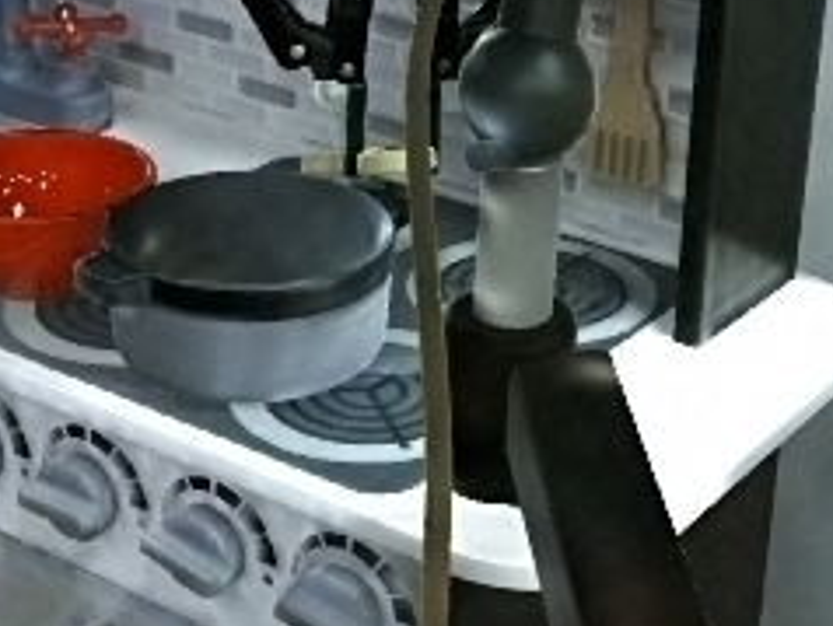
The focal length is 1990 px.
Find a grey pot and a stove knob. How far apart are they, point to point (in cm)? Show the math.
Grey pot: pixel (211, 319), depth ≈ 79.4 cm
Stove knob: pixel (78, 505), depth ≈ 84.4 cm
Difference across the image ≈ 10.4 cm
Depth difference = 84.4 − 79.4 = 5.0 cm
Distance = √(difference across the image² + depth difference²) = √(10.4² + 5.0²) = 11.5 cm
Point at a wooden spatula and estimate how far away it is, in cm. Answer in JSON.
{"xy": [642, 152], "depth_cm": 96.3}
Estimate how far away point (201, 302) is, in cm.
79.2
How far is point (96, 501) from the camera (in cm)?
84.5
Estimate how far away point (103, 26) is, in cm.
108.2
